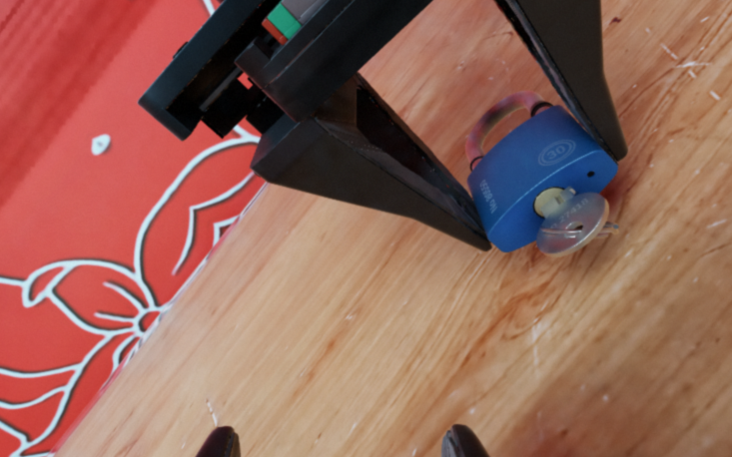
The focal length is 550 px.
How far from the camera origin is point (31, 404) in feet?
1.66

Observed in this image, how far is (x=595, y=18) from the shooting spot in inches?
4.60

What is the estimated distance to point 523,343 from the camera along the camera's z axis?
178 millimetres

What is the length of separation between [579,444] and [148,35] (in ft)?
1.47

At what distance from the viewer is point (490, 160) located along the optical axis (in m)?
0.17

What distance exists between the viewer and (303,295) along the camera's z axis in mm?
312

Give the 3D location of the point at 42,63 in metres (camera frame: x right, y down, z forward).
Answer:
(-0.264, -0.135, 0.433)

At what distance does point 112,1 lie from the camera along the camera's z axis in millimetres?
438

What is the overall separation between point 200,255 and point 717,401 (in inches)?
18.10

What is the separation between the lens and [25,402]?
0.50 m

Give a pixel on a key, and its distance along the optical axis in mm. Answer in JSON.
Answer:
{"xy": [559, 231], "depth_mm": 139}

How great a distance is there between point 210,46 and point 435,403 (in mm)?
138

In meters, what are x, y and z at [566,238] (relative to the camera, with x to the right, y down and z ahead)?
(0.048, 0.003, 0.136)

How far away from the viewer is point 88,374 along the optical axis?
51.6cm

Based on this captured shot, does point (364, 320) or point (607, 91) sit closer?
point (607, 91)

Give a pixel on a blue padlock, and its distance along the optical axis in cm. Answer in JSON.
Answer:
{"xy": [567, 150], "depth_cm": 15.0}

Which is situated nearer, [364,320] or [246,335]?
[364,320]

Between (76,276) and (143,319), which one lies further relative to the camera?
(143,319)
